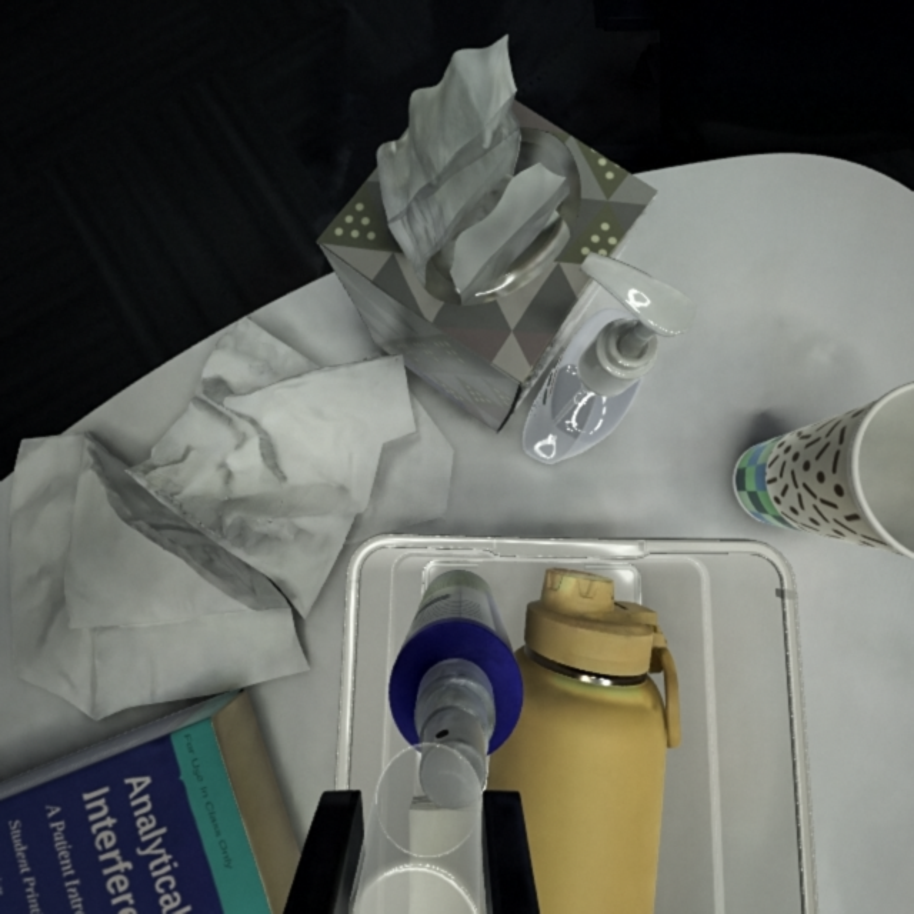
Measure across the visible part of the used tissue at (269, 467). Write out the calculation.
Physical span ≈ 14.2 cm
Opposite edges: (216, 542), (344, 364)
Apparent span = sqrt((344 - 216)^2 + (542 - 364)^2) = 219 px
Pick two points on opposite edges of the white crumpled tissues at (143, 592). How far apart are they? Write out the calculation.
Physical span ≈ 16.9 cm
Opposite edges: (113, 455), (168, 701)
Apparent span = sqrt((168 - 113)^2 + (701 - 455)^2) = 252 px
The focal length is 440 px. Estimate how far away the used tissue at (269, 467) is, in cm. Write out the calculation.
Distance = focal length * physical span / apparent span = 440 * 14.2 / 219 = 28.5 cm
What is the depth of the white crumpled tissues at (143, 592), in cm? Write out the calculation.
Distance = focal length * physical span / apparent span = 440 * 16.9 / 252 = 29.5 cm
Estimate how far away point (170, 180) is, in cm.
112.6
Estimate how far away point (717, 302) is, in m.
0.328
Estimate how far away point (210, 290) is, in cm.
109.4
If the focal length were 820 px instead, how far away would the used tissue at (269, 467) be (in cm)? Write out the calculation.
Distance = focal length * physical span / apparent span = 820 * 14.2 / 219 = 53.2 cm
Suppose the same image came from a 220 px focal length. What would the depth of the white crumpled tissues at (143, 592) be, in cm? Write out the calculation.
Distance = focal length * physical span / apparent span = 220 * 16.9 / 252 = 14.8 cm
